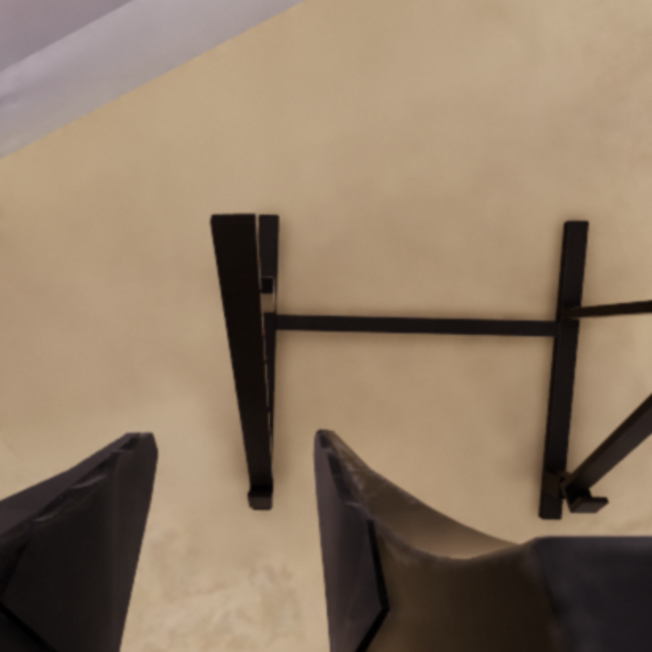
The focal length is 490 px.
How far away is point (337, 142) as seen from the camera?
26.1 centimetres

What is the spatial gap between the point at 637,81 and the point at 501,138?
6.8 cm

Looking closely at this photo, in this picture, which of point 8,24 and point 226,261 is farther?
point 8,24

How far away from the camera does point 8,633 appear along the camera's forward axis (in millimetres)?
63

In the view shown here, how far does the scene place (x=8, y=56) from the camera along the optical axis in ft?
0.83

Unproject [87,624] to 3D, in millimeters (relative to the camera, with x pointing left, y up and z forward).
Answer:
(48, -61, 86)

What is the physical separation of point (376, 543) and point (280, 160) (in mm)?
218

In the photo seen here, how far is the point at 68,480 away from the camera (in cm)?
9.1

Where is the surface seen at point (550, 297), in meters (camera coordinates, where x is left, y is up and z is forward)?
(-0.110, 0.011, 0.270)

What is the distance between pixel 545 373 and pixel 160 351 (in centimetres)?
20.0

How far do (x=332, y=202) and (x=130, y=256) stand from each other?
10.6cm

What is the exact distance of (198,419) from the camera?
248 mm

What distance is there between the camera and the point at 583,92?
0.27 meters

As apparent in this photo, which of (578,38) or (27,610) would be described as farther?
(578,38)

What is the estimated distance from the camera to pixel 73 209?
0.24m

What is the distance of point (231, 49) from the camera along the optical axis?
25.7 centimetres

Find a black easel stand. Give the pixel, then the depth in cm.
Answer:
(251,269), 13.6 cm

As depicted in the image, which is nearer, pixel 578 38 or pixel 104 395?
pixel 104 395
